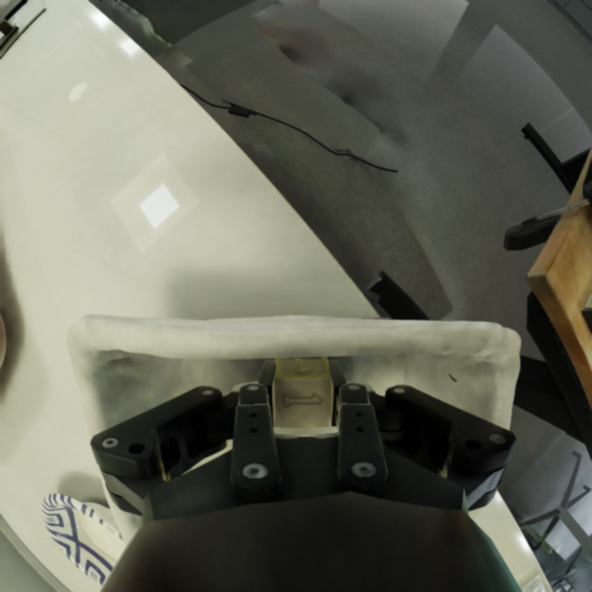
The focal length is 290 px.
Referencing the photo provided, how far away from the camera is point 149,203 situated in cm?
18.2

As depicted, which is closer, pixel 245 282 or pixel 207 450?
pixel 207 450

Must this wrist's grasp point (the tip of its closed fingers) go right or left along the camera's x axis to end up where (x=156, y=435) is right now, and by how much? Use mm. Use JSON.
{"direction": "left", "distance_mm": 48}

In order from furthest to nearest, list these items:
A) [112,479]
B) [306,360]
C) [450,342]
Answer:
[306,360] → [450,342] → [112,479]

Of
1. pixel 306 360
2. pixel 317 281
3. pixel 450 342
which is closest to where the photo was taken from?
pixel 450 342

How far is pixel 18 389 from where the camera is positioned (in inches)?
7.31

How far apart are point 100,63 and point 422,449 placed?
1.350ft

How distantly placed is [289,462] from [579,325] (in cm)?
27.7

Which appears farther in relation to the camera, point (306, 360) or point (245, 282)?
point (245, 282)

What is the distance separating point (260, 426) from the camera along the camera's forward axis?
0.257 feet

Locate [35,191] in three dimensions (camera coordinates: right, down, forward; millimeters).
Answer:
(-254, -102, 186)

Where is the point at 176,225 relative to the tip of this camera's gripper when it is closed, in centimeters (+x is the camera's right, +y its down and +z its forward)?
(-8.4, -9.5, 2.0)

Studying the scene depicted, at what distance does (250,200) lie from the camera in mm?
180

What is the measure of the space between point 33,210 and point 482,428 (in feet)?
1.16

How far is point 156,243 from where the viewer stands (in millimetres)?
181

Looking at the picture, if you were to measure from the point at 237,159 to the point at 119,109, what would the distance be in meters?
0.14

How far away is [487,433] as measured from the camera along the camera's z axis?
7.0 centimetres

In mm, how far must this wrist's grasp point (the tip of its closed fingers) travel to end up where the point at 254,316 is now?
48

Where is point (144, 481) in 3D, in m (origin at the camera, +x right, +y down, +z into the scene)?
(-0.043, 0.053, 0.062)

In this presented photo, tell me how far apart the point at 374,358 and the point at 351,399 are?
7.0 centimetres

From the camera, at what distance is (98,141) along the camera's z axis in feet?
0.60

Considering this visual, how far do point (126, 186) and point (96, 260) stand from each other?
0.201ft

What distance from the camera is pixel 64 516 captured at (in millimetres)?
164

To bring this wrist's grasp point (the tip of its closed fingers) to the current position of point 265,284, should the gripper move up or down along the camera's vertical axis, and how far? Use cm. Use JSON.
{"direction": "up", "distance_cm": 5.4}

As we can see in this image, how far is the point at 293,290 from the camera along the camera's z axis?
179mm

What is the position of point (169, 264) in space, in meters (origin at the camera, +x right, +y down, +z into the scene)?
(-0.085, -0.021, 0.181)

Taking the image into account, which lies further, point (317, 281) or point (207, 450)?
point (317, 281)
